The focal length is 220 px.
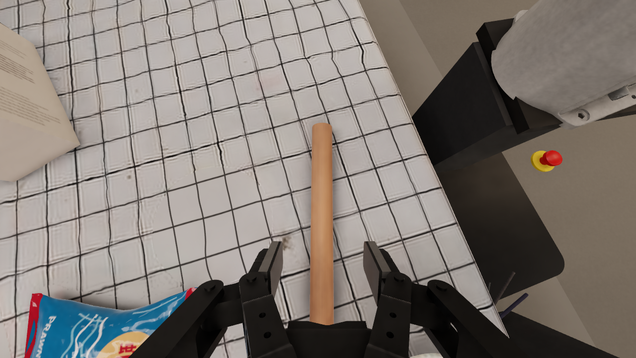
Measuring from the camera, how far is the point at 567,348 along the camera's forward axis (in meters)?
0.368

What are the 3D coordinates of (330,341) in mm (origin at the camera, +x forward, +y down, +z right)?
(78, 58, 4)

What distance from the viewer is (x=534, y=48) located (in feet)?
0.838

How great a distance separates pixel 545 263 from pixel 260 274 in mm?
1032

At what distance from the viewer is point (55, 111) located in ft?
0.958

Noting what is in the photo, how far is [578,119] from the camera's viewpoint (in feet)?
0.904

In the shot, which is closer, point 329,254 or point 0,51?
point 329,254

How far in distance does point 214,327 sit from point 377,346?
77mm

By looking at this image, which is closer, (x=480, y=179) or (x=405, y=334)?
(x=405, y=334)

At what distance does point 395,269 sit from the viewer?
4.91 inches

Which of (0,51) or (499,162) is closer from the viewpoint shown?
(0,51)

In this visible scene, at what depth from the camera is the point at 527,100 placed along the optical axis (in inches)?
11.14

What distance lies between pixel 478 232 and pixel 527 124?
610mm

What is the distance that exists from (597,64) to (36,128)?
0.619 metres

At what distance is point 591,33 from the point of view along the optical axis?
0.212 metres

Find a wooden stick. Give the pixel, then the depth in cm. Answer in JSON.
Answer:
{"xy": [319, 235], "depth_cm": 24.0}

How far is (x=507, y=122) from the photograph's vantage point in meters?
0.299

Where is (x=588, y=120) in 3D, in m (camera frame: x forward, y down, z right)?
(0.275, -0.074, 0.345)
